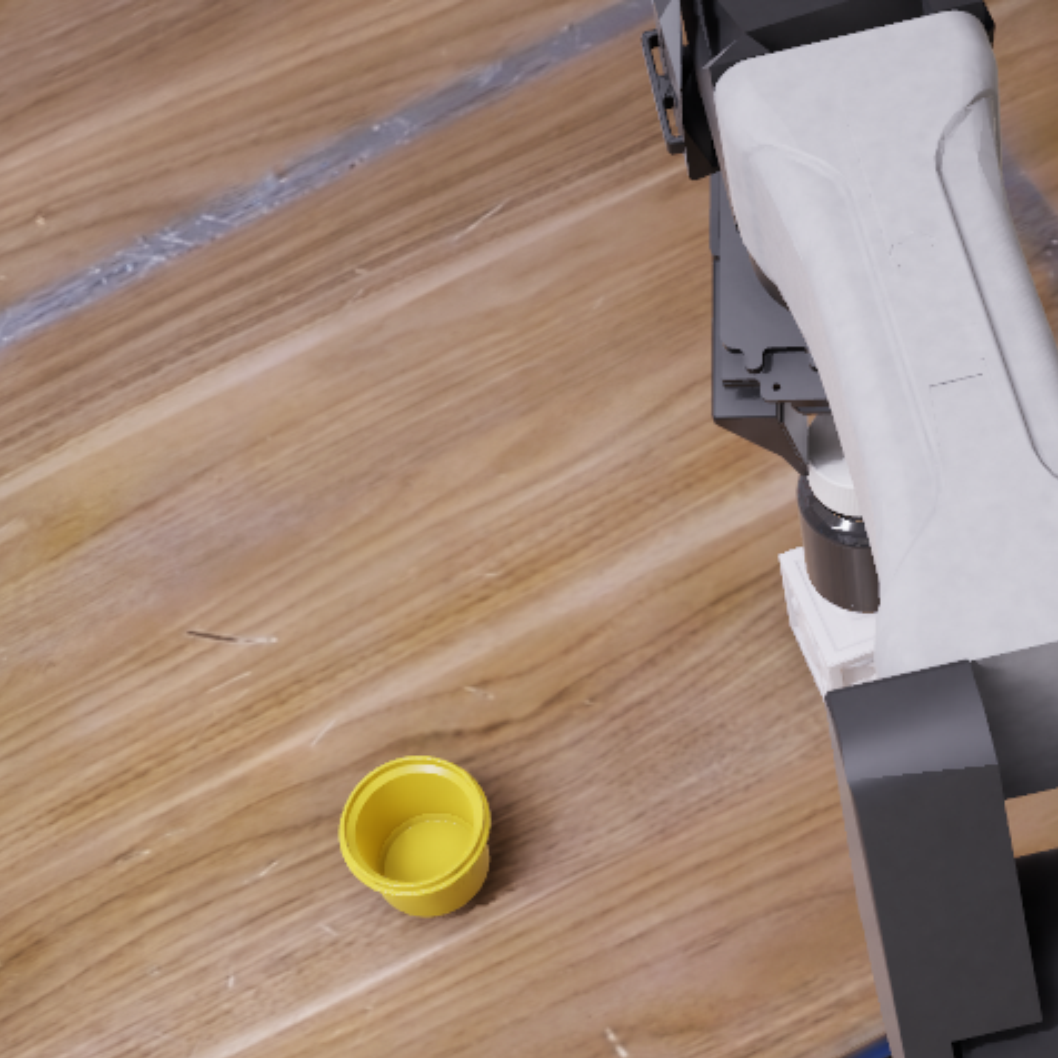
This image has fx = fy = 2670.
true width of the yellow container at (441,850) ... 0.054 m
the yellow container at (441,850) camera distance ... 1.007 m
